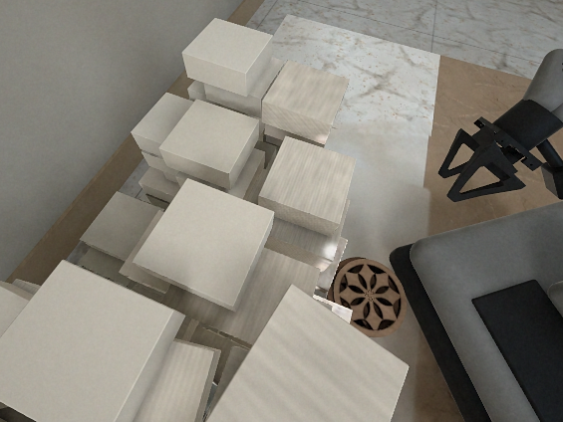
Quick check: the wooden block seen at x=204, y=132 wider than 26 centimetres? Yes or no?

No

Tell me the distance between the camera and the wooden block seen at x=204, y=132. Reply in plain English.

Seen from the camera, the wooden block seen at x=204, y=132 lies at a depth of 37.8 centimetres.

